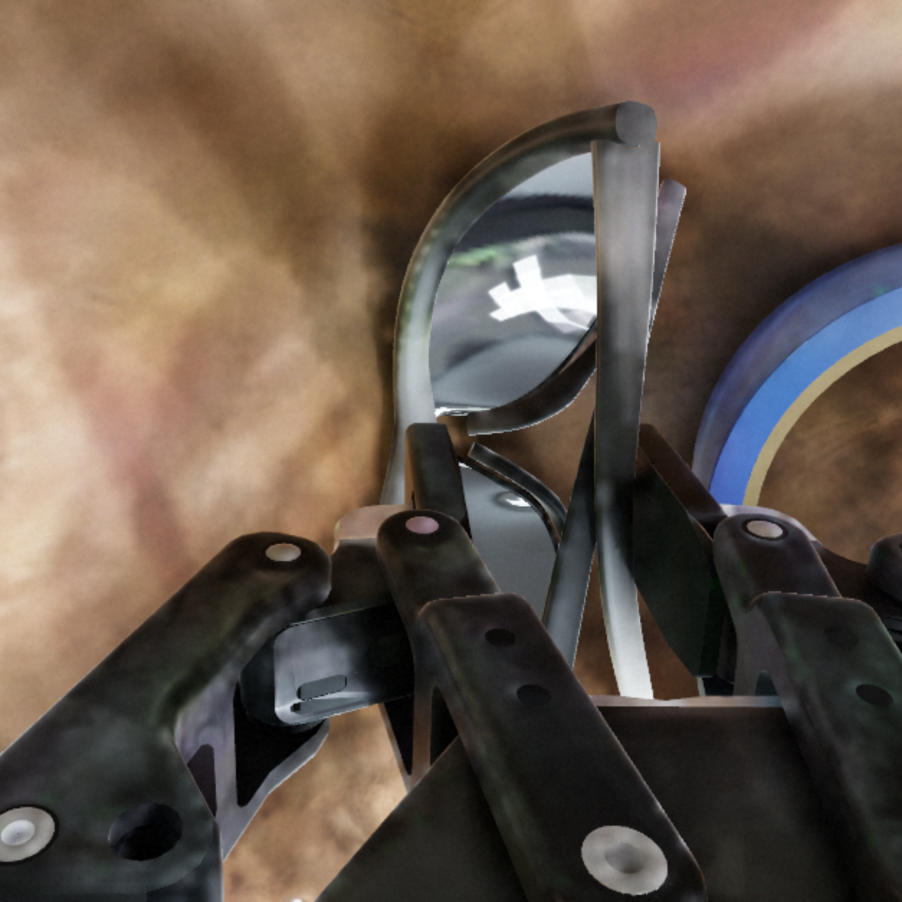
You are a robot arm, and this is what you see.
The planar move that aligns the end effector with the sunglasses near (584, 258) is 12 mm to the right and 36 mm up.
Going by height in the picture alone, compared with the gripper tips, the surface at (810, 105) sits higher.
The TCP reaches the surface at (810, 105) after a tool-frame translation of 48 mm to the right, 63 mm up and 11 mm forward.
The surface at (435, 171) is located 57 mm from the end effector's fingertips.
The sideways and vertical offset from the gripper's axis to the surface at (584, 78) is 9 mm to the right and 68 mm up.
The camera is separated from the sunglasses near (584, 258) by 175 mm.
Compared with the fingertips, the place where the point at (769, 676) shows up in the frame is lower.
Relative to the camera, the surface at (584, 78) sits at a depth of 162 mm.
